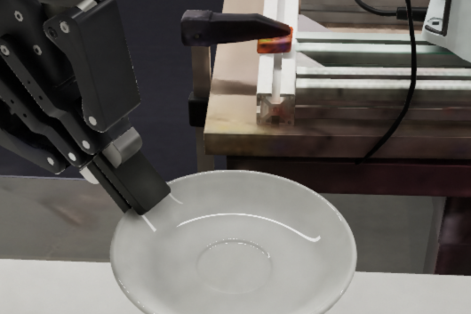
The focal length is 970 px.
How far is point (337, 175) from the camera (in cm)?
98.1
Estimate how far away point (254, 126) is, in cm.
95.0
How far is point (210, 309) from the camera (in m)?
0.464
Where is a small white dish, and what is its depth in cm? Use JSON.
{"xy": [197, 253], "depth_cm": 49.1}
